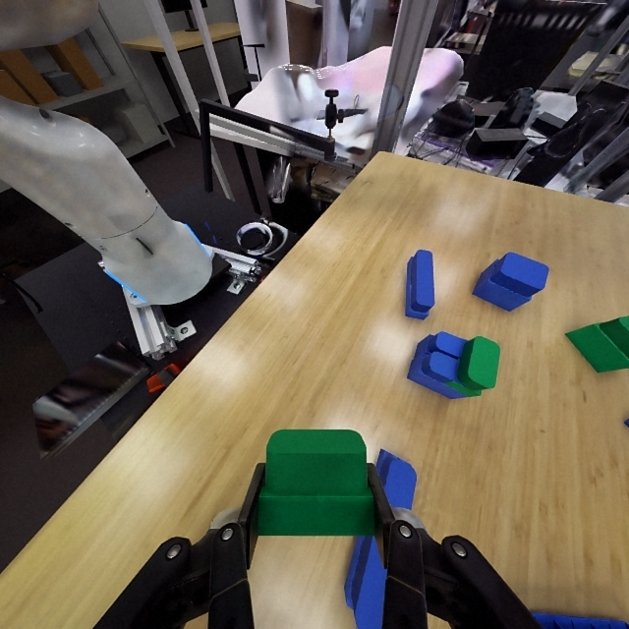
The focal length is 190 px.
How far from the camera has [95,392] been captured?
13.31 inches

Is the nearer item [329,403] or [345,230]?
[329,403]

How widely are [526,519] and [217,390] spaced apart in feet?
1.297

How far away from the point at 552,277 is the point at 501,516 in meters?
0.412

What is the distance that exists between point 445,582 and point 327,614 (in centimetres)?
21.8

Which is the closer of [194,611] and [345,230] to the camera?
[194,611]

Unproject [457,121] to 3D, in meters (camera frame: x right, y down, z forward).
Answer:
(0.447, -0.604, 0.592)

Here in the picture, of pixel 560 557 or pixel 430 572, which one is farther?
pixel 560 557

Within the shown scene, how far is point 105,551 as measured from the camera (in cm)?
20.2

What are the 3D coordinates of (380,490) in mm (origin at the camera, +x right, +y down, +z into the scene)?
(36, 96, 103)

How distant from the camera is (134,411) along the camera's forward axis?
33.9cm

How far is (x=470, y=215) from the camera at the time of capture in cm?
45.2

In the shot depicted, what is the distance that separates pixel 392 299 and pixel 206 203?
67.7 cm

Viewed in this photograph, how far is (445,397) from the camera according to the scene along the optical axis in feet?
0.871

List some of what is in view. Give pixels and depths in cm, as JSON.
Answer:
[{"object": "short blue toy brick", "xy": [492, 285], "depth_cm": 31.3}, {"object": "long blue toy brick", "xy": [425, 289], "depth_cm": 30.5}, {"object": "dark glossy box", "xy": [54, 431], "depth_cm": 31.0}, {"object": "small green toy brick", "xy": [324, 474], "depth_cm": 10.4}]

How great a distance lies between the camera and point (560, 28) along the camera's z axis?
2.711 ft

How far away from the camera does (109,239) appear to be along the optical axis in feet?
0.833

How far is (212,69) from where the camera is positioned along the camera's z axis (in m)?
0.947
